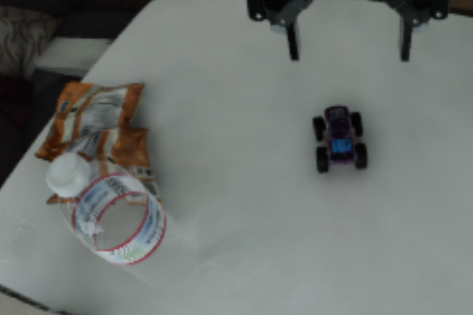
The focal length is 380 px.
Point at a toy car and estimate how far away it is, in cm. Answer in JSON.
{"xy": [338, 130], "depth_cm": 35.6}
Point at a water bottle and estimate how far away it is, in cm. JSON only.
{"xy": [122, 215], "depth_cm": 24.1}
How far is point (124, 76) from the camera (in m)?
0.589
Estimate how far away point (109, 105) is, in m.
0.512
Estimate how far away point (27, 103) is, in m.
1.134
